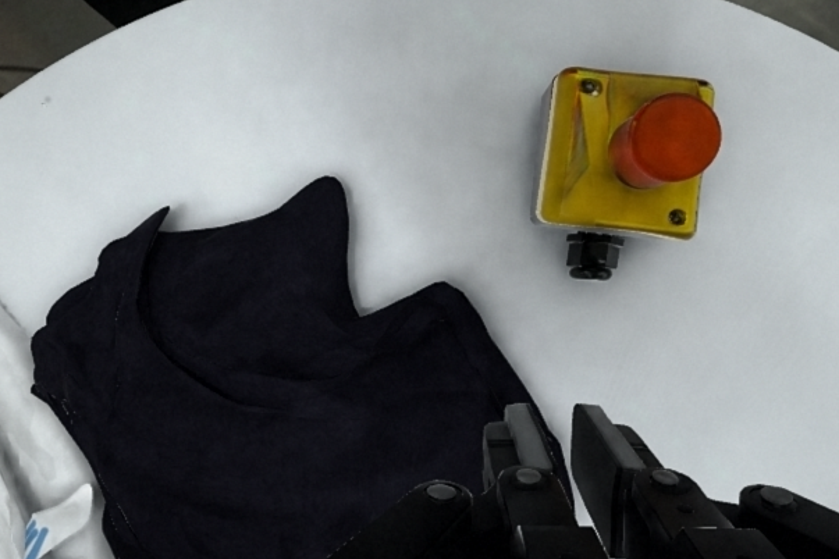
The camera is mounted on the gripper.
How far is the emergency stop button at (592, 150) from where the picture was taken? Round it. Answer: 0.28 m
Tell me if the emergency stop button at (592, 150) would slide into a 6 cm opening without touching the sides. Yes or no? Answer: no
